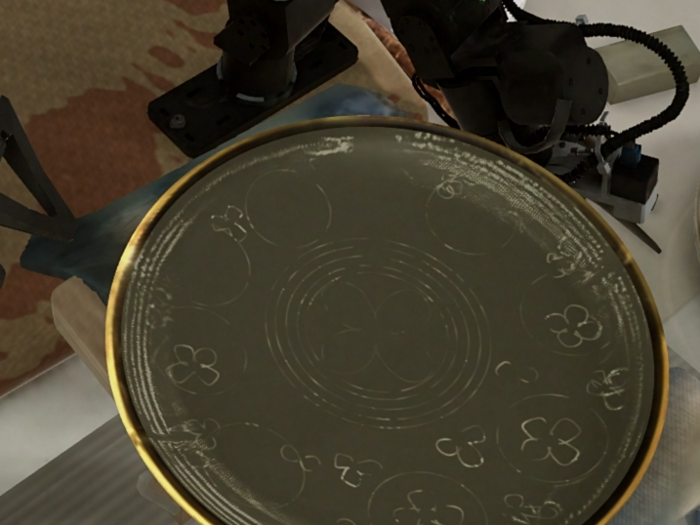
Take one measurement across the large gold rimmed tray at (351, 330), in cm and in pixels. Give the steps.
Physical size: about 33.4 cm
Edge pixels: (106, 355), (667, 355)
Size in pixels = 667 - 106 = 561 px
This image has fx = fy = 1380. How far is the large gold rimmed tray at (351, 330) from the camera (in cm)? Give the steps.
Distance = focal length * physical size / size in pixels = 1380 * 33.4 / 561 = 82.2 cm
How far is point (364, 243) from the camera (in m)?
0.888
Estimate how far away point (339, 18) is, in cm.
131.7
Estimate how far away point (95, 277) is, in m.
0.891
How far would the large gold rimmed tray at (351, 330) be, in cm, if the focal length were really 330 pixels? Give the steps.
Distance = focal length * physical size / size in pixels = 330 * 33.4 / 561 = 19.6 cm
